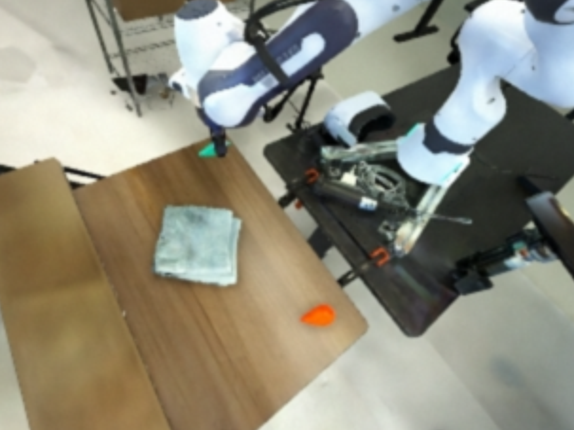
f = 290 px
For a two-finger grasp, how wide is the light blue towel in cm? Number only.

17

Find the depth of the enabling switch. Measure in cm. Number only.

74

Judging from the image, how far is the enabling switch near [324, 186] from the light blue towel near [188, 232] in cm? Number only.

35

